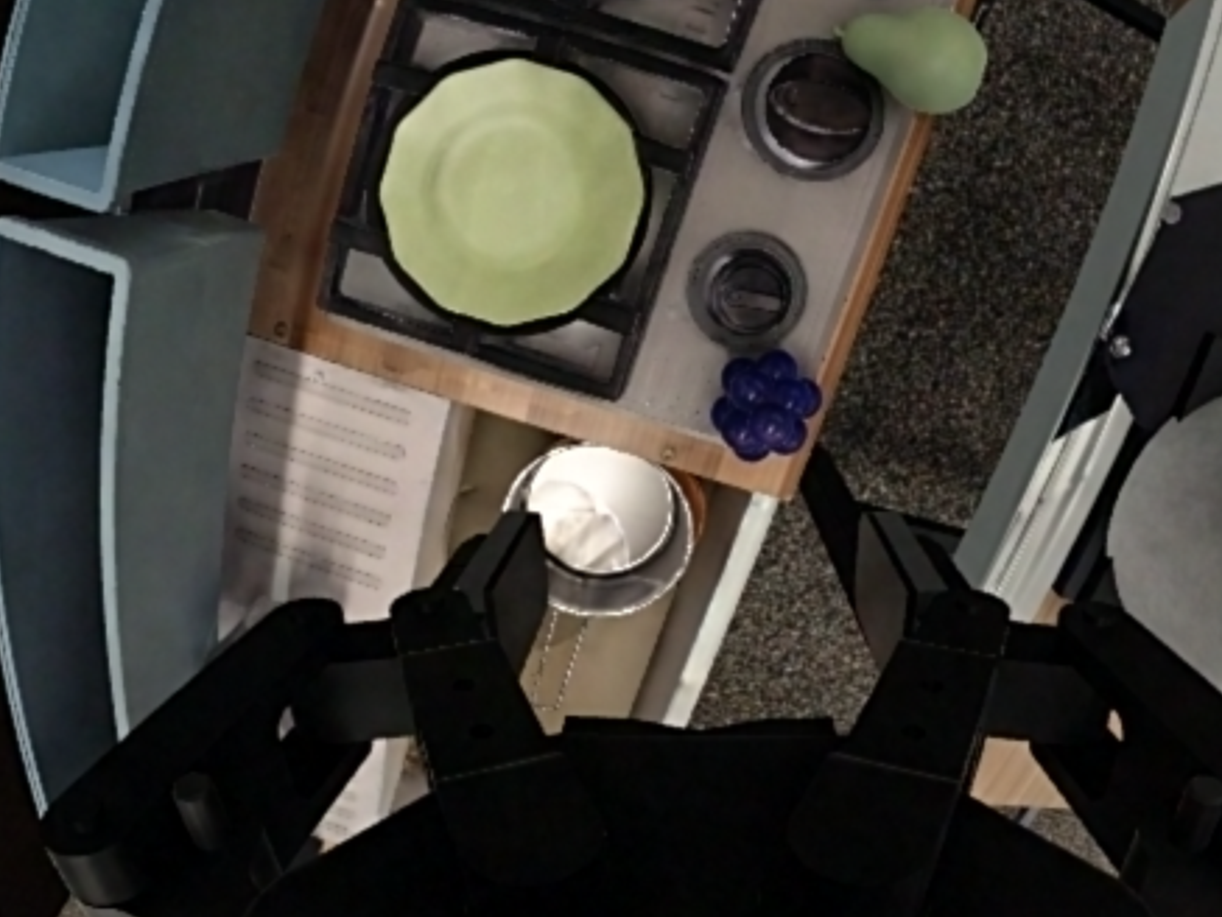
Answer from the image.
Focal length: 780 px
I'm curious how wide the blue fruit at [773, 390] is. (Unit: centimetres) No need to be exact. The true width of the blue fruit at [773, 390] is 5 centimetres.
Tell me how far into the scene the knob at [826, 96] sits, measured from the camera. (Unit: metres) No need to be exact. The range from the camera to the knob at [826, 96] is 0.28 metres.
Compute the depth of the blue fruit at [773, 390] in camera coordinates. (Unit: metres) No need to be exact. The estimated depth of the blue fruit at [773, 390] from the camera is 0.31 metres.
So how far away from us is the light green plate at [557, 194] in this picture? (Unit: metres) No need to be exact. Seen from the camera, the light green plate at [557, 194] lies at a depth of 0.28 metres.
